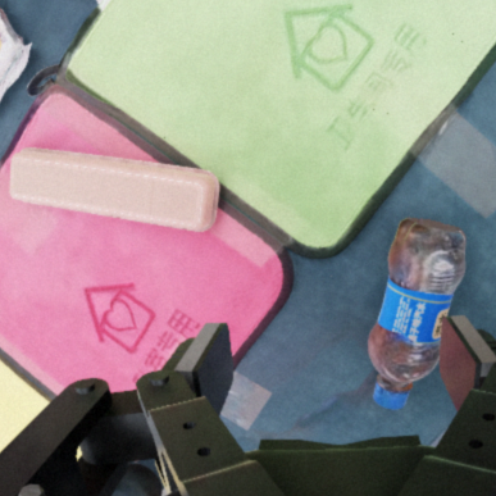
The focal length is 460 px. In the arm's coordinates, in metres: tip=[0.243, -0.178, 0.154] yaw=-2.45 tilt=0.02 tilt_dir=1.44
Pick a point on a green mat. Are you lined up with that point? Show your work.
Green mat: pixel (228, 66)
Where the gripper would land: (336, 220)
Error right in the image ≈ -0.083 m
Error up in the image ≈ 0.131 m
Image right, in the arm's axes = (cos(yaw), sin(yaw)) = (cos(-2.45), sin(-2.45)) = (-0.770, -0.638)
Image up, in the arm's axes = (-sin(yaw), cos(yaw)) = (0.638, -0.770)
Move = error right × image right + error up × image up = -0.083 × (-0.770, -0.638) + 0.131 × (0.638, -0.770) = (0.147, -0.048) m
Goal = tip + move = (0.243, -0.178) + (0.147, -0.048) = (0.390, -0.226) m
Length of the move = √(0.147² + (-0.048)²) = 0.155 m
Lined up (within 0.02 m)? 0.155 ≥ 0.02, so no
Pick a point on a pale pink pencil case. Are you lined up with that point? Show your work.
Pale pink pencil case: pixel (159, 191)
Where the gripper would land: (336, 220)
Error right in the image ≈ -0.137 m
Error up in the image ≈ 0.034 m
Image right, in the arm's axes = (cos(yaw), sin(yaw)) = (cos(-2.45), sin(-2.45)) = (-0.770, -0.638)
Image up, in the arm's axes = (-sin(yaw), cos(yaw)) = (0.638, -0.770)
Move = error right × image right + error up × image up = -0.137 × (-0.770, -0.638) + 0.034 × (0.638, -0.770) = (0.127, 0.061) m
Goal = tip + move = (0.243, -0.178) + (0.127, 0.061) = (0.370, -0.117) m
Length of the move = √(0.127² + 0.061²) = 0.141 m
Lined up (within 0.02 m)? 0.141 ≥ 0.02, so no
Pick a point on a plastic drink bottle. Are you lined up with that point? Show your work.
Plastic drink bottle: pixel (436, 264)
Where the gripper would land: (336, 220)
Error right in the image ≈ 0.070 m
Error up in the image ≈ -0.022 m
Image right, in the arm's axes = (cos(yaw), sin(yaw)) = (cos(-2.45), sin(-2.45)) = (-0.770, -0.638)
Image up, in the arm's axes = (-sin(yaw), cos(yaw)) = (0.638, -0.770)
Move = error right × image right + error up × image up = 0.070 × (-0.770, -0.638) + (-0.022) × (0.638, -0.770) = (-0.068, -0.028) m
Goal = tip + move = (0.243, -0.178) + (-0.068, -0.028) = (0.175, -0.206) m
Length of the move = √((-0.068)² + (-0.028)²) = 0.074 m
Lined up (within 0.02 m)? 0.074 ≥ 0.02, so no
